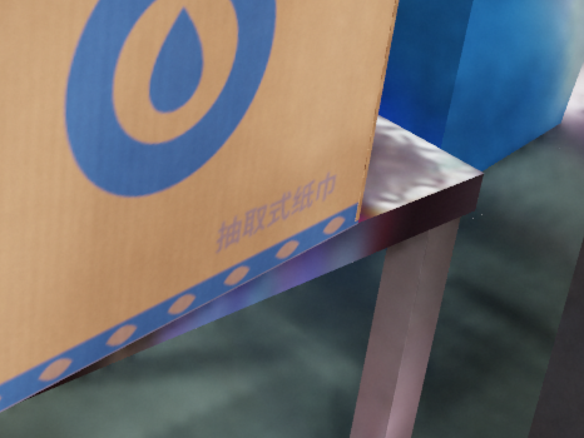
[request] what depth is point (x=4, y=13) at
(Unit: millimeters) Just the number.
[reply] 567
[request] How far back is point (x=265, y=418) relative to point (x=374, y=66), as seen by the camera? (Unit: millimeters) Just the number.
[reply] 642
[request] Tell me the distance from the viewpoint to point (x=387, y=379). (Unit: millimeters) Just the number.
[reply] 1046
